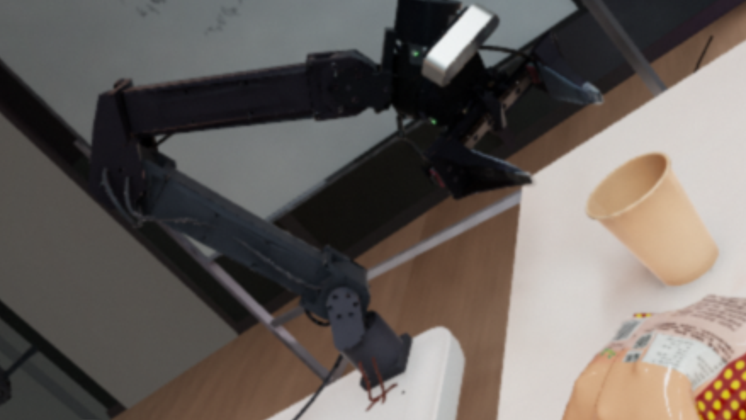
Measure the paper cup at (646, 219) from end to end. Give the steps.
Physical size ≈ 11.3 cm
Edge pixels: (617, 166), (682, 285)
Size in the image = √((682 - 617)² + (285 - 166)²) = 136 px
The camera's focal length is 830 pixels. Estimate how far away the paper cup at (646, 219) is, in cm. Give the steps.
Distance = focal length · physical size / size in the image = 830 · 11.3 / 136 = 69.0 cm
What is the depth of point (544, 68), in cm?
74.2
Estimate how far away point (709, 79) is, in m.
0.922
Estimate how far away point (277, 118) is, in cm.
83.4
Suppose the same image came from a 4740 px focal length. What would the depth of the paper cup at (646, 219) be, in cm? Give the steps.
Distance = focal length · physical size / size in the image = 4740 · 11.3 / 136 = 393.8 cm
